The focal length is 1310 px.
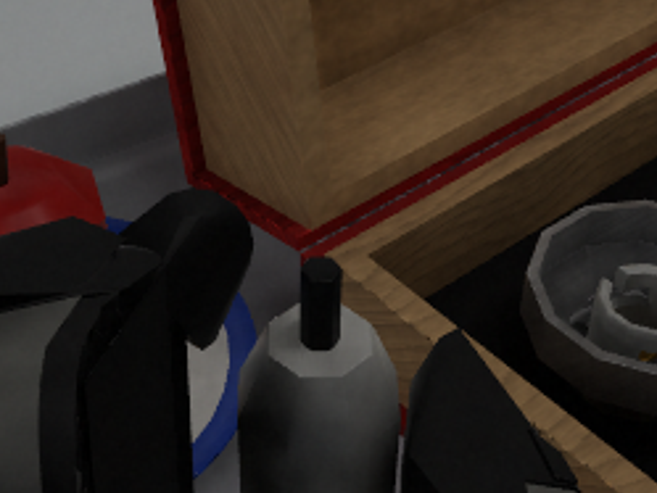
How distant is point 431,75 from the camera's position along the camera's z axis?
33.1 centimetres

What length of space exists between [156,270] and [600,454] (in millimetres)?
162

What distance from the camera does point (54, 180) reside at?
253 mm

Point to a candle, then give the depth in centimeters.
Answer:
(315, 380), 12.1 centimeters

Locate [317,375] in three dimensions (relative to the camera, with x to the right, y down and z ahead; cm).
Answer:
(-0.1, 1.2, 12.1)

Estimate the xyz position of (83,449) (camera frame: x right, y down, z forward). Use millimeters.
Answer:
(-18, 15, 97)

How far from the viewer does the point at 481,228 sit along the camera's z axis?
1.036 feet

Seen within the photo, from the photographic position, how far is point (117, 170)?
351 mm

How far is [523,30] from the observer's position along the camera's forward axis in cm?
34.6

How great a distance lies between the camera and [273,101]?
0.909ft

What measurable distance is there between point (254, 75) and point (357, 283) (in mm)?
50

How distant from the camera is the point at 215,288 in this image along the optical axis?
0.362 feet

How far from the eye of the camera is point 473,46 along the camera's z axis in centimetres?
34.2

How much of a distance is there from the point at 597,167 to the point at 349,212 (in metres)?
0.079
